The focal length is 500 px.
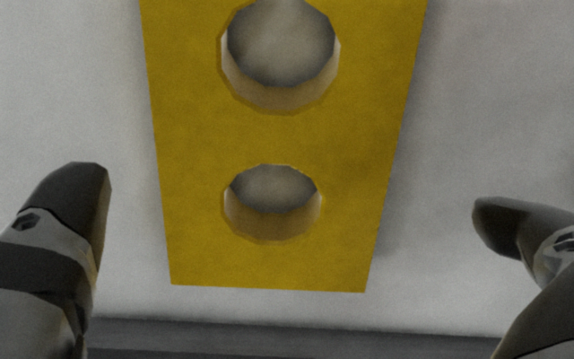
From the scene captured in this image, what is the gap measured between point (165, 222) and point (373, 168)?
0.186ft

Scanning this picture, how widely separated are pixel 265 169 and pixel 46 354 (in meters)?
0.085

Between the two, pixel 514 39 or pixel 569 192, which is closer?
pixel 514 39

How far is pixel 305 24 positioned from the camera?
0.385 ft

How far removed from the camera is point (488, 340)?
182 mm

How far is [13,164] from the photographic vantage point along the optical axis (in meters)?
0.141

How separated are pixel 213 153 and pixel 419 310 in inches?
3.94

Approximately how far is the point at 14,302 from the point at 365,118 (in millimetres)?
79

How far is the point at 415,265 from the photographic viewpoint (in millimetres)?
163

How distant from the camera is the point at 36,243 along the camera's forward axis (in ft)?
0.257

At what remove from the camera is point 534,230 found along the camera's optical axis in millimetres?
79

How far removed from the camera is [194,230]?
0.135 metres

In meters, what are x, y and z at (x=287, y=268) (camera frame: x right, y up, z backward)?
(0.000, -0.026, -0.144)

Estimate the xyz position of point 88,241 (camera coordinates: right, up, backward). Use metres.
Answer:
(-0.034, -0.011, -0.084)

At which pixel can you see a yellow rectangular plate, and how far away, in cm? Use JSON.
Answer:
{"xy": [336, 236], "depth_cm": 13.7}

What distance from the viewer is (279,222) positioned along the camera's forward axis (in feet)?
0.477

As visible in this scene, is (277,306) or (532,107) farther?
(277,306)

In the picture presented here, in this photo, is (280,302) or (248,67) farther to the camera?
(280,302)
